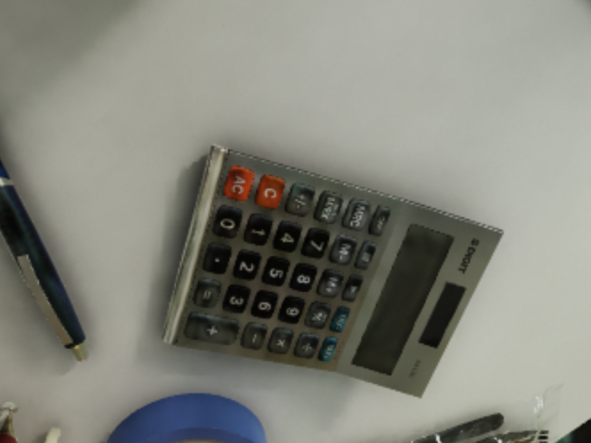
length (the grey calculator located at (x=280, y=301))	140 millimeters.
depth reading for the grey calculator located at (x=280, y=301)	204 millimeters.
